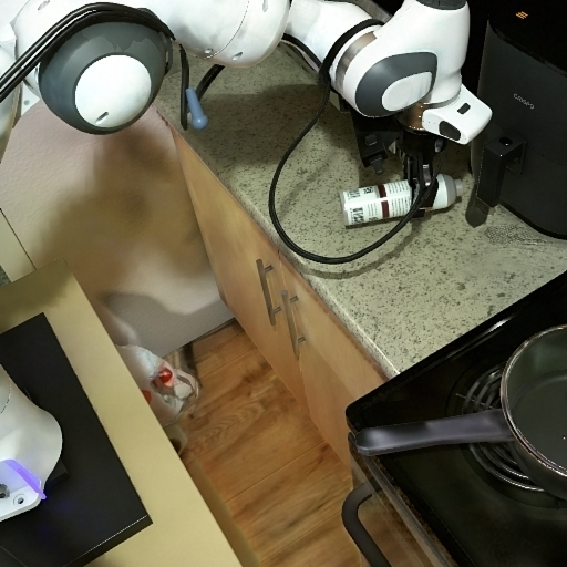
Input: Estimate how far from the lens the wooden cabinet door at x=317, y=333 is. (in m) Leave out the unit.
Output: 1.40
Input: camera distance: point x=492, y=371 less than point x=225, y=99?
Output: yes
Input: Given 0.6m, is point x=424, y=189 nearer the camera than that?
Output: no
